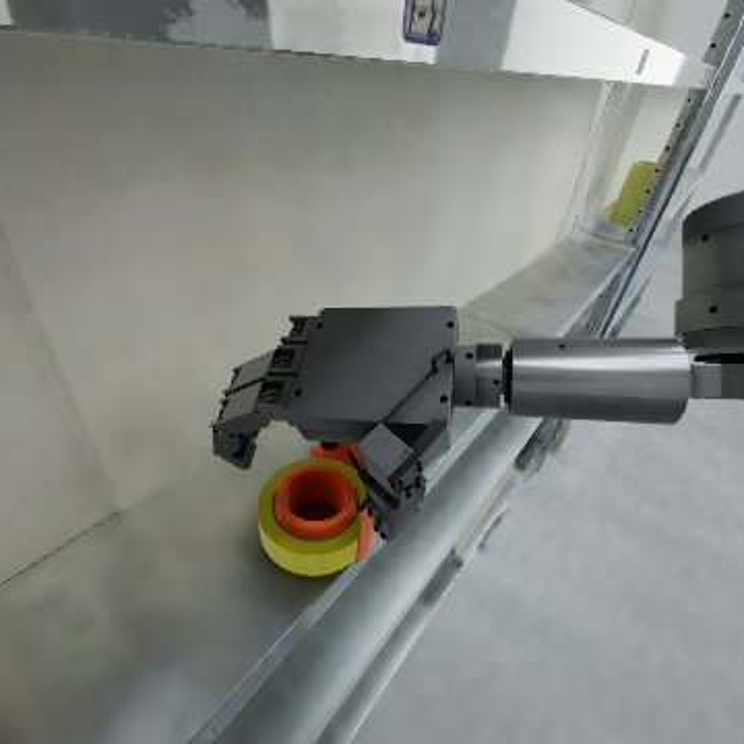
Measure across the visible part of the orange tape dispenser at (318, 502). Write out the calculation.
True span: about 7.1 cm
Edge pixels: (274, 502), (355, 502)
Apparent span = 355 - 274 = 81 px
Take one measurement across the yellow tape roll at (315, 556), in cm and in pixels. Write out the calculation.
True span: about 10.7 cm
Edge pixels: (297, 574), (320, 458)
Apparent span = sqrt((320 - 297)^2 + (574 - 458)^2) = 118 px
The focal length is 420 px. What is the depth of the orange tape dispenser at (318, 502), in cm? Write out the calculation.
Depth = focal length * true span / apparent span = 420 * 7.1 / 81 = 36.8 cm
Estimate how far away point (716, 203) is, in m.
0.227
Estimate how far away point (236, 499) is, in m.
0.427
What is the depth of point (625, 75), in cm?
40.0
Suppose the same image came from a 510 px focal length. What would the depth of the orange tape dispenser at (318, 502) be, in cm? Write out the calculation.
Depth = focal length * true span / apparent span = 510 * 7.1 / 81 = 44.7 cm
